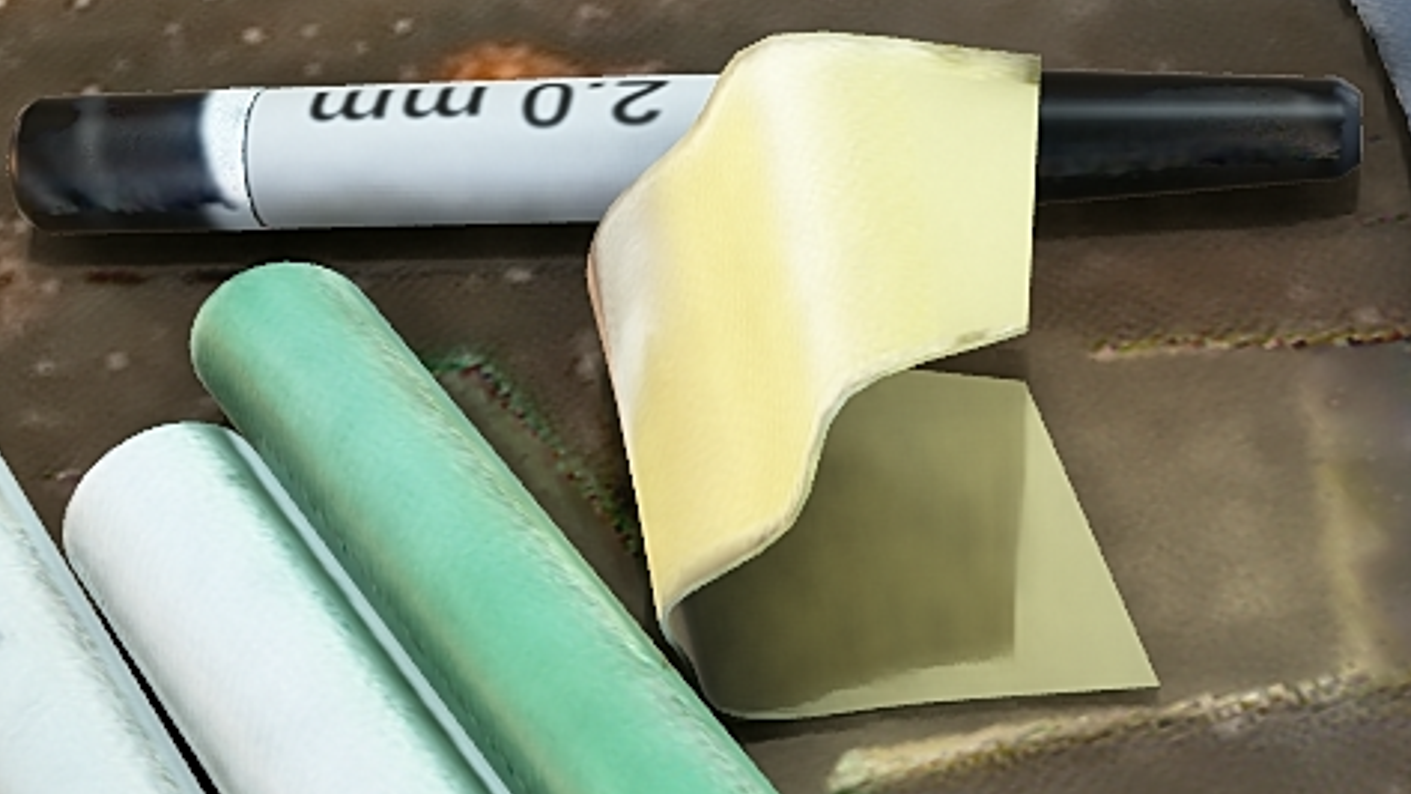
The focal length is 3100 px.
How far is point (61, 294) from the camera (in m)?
0.348
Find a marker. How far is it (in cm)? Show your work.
Pixel: (568, 120)
Endpoints: (362, 87), (366, 226)
Span in pixels = √((366 − 362)² + (226 − 87)²) = 139 px
Physical span ≈ 1.5 cm
Distance from the camera = focal length × physical span ÷ span in pixels = 3100 × 1.5 ÷ 139 = 33.5 cm
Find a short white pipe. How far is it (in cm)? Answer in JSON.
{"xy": [195, 565], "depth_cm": 28.8}
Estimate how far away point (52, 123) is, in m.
0.343
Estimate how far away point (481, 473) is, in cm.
29.4
